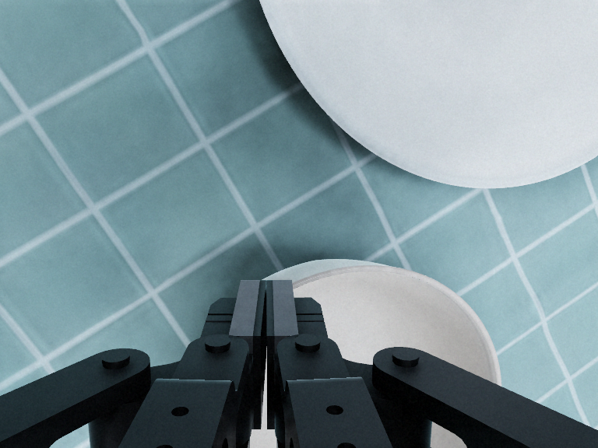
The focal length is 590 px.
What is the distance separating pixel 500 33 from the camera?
0.780 feet

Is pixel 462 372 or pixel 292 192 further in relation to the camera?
pixel 292 192

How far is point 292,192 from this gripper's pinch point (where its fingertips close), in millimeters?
90

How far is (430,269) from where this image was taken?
262 millimetres

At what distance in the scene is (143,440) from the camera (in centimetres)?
7.8

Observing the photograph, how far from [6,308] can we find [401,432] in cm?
16.4

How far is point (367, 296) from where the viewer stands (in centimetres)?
24.3

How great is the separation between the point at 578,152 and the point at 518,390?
0.12m

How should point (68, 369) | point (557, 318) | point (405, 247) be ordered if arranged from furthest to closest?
point (557, 318) > point (405, 247) > point (68, 369)

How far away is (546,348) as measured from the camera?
0.29 m

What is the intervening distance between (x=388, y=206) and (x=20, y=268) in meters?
0.14

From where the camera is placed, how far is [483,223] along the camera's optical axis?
0.26 m

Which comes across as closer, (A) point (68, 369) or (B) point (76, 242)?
(A) point (68, 369)

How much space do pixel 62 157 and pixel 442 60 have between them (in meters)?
0.15

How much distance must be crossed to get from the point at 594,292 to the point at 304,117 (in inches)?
6.75

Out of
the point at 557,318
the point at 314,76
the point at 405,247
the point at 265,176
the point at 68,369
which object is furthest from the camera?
the point at 557,318

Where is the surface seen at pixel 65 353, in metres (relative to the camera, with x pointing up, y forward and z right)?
(-0.049, 0.224, -0.088)

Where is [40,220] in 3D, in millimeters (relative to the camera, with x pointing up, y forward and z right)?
(1, 211, -92)

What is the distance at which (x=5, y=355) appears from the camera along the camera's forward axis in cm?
21.8

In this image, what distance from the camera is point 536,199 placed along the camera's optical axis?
26.9 centimetres

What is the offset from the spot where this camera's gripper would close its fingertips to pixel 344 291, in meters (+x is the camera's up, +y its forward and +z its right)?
(-0.001, 0.087, 0.027)

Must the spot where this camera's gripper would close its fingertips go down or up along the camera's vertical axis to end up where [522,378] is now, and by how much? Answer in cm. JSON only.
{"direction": "down", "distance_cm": 5.0}

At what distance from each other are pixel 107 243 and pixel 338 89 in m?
0.10

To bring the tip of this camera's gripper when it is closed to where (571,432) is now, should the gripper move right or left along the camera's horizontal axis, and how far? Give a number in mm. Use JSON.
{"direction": "right", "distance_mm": 49}

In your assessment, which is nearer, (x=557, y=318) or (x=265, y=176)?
(x=265, y=176)

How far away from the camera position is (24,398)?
97mm

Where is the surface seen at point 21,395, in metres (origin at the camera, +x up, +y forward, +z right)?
(-0.028, 0.098, -0.046)
